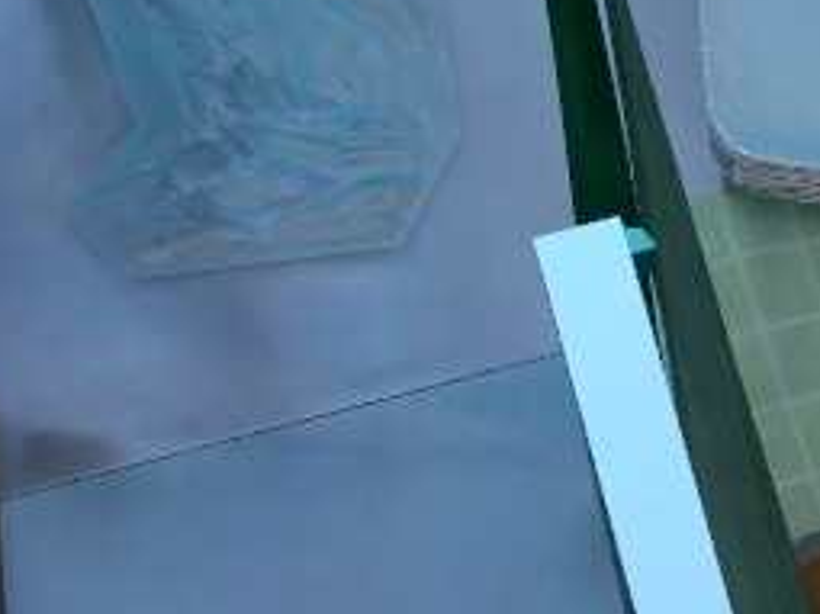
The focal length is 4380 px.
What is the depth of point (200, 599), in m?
2.57
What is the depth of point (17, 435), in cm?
259.8
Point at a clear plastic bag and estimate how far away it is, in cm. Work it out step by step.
Position in the image: (284, 110)
Opposite edges: (122, 87), (452, 77)
Apparent span = sqrt((452 - 122)^2 + (87 - 77)^2) = 330 px
True span ≈ 20.1 cm
Distance from the camera = focal length * true span / apparent span = 4380 * 20.1 / 330 = 266.8 cm
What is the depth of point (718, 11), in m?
2.62
